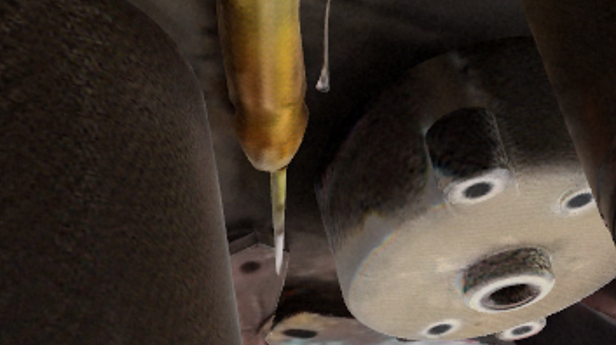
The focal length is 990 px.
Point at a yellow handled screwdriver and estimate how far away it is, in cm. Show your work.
Location: (267, 103)
Endpoints: (232, 125), (306, 120)
Apparent size = √((306 - 232)² + (125 - 120)²) = 74 px
Physical size ≈ 1.6 cm
Distance = focal length · physical size / apparent size = 990 · 1.6 / 74 = 21.4 cm
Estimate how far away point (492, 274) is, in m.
0.234
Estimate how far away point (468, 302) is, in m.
0.244
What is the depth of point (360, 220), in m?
0.230
